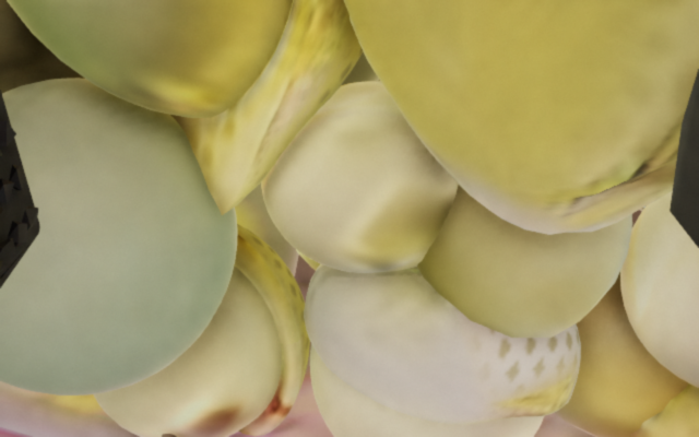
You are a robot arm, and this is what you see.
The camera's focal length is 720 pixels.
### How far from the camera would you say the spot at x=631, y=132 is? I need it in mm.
Seen from the camera, the spot at x=631, y=132 lies at a depth of 141 mm.

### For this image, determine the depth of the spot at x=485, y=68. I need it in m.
The depth of the spot at x=485, y=68 is 0.154 m.

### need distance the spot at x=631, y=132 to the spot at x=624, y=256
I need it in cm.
Taking depth into account, the spot at x=631, y=132 and the spot at x=624, y=256 are 9.1 cm apart.

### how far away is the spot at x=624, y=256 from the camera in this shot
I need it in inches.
Looking through the camera, the spot at x=624, y=256 is about 8.8 in away.

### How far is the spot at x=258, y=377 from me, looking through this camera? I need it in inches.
The z-distance from the camera to the spot at x=258, y=377 is 10.4 in.

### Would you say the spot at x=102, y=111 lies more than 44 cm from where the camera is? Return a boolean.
false

